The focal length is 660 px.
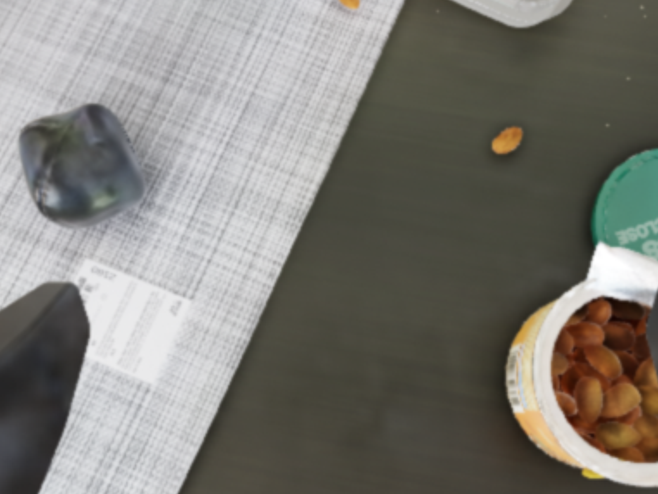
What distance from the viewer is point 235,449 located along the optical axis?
0.324m

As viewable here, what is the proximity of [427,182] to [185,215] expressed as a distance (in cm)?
12.9

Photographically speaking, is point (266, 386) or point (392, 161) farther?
point (392, 161)

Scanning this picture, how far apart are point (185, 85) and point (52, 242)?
109 mm

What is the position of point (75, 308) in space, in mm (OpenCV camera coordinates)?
(-37, 9, 98)

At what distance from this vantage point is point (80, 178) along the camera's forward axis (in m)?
0.307

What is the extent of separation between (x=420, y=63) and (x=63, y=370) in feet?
1.012

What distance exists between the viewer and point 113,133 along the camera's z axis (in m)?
0.318

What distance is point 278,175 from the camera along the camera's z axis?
35.4 cm

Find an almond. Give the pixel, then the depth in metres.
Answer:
(620, 401), 0.279 metres

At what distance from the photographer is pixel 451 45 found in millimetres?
366

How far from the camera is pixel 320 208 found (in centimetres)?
34.9

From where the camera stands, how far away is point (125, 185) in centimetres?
31.8

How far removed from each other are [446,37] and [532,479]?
0.782 feet

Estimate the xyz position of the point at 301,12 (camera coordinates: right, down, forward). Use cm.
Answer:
(-1.5, -13.3, 37.5)

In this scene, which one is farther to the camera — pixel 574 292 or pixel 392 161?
pixel 392 161

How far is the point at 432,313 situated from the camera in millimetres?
332
